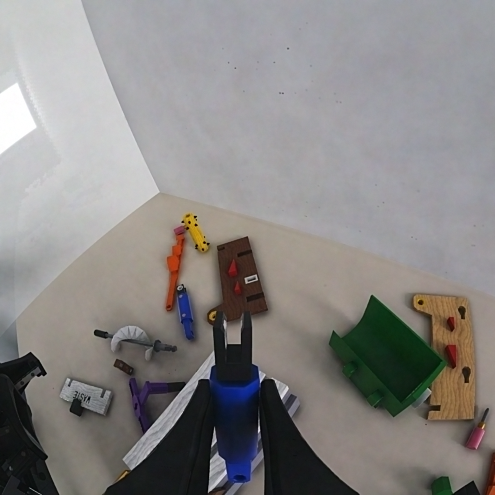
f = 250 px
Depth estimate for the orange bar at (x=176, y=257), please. 20.1 inches
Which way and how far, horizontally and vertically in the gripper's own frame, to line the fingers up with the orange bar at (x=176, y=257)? 5.6 inches to the left, then 3.6 inches down
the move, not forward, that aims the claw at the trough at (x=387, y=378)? 7.1 inches to the right, then 5.6 inches down
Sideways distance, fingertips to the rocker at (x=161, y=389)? 4.3 inches to the left
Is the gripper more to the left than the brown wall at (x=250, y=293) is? yes
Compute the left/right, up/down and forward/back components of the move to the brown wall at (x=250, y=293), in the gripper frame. 0.4 inches to the right, then 4.3 inches down, then 11.2 inches forward
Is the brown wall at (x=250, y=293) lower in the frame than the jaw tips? no
